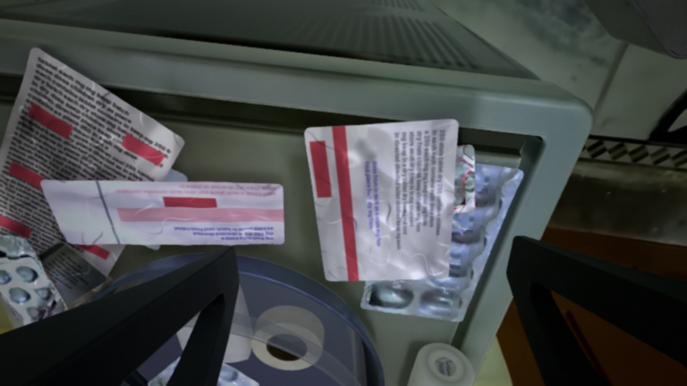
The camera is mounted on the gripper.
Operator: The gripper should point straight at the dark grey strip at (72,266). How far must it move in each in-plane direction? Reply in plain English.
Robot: The planar move that aligns the end effector with the dark grey strip at (72,266) is 16.4 centimeters to the left and 6.8 centimeters down.
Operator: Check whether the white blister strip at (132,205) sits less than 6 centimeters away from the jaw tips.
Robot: no
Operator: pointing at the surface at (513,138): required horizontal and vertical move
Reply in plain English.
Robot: Lining the jaws up with the surface at (513,138) requires a translation of 7.9 centimeters to the right and 0.6 centimeters up.
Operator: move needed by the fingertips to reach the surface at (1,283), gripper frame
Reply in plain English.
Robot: The TCP reaches the surface at (1,283) after a tool-frame translation of 20.9 centimeters to the left, 7.9 centimeters down and 8.7 centimeters forward.
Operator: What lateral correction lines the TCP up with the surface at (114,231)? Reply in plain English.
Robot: In the left-right direction, the surface at (114,231) is displaced from the claw by 13.0 centimeters to the left.
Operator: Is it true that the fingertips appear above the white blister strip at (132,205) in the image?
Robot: No.
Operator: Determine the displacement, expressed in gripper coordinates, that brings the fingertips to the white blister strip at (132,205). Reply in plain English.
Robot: Using the gripper's own axes, the move from the fingertips to the white blister strip at (132,205) is 11.6 centimeters to the left, 2.4 centimeters down and 8.0 centimeters forward.
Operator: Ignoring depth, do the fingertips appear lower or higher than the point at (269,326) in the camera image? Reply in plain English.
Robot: The fingertips are higher in the camera image.
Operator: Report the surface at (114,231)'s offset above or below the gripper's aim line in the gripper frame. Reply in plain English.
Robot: The up/down offset of the surface at (114,231) from the tool axis, in the gripper's frame, is 4.1 centimeters down.
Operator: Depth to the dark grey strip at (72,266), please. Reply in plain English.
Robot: Relative to the camera, the dark grey strip at (72,266) sits at a depth of 22.8 centimeters.
